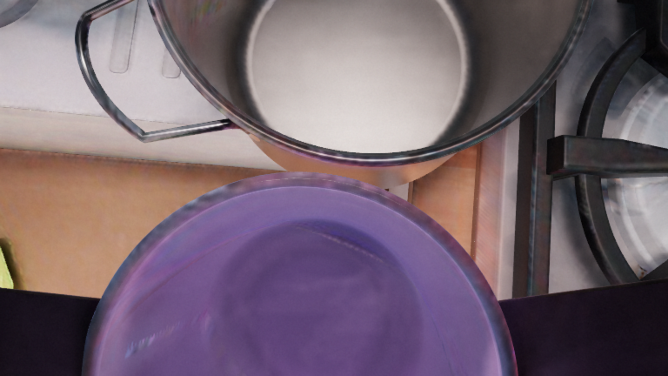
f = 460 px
1. What's the camera depth reading for the spot at (219,255)?
Estimated at 8.7cm.
2. ok so the spot at (546,55) and the spot at (494,210), which one is further away from the camera in this shot
The spot at (494,210) lies farther out.
3. Of the spot at (271,243) and the spot at (303,5), which sits deeper in the scene?
The farther one is the spot at (303,5).
4. how far between the spot at (494,210) and the spot at (292,369)
~8.1cm
5. hey which is further back, the spot at (292,369) or the spot at (223,17)
The farther one is the spot at (223,17).
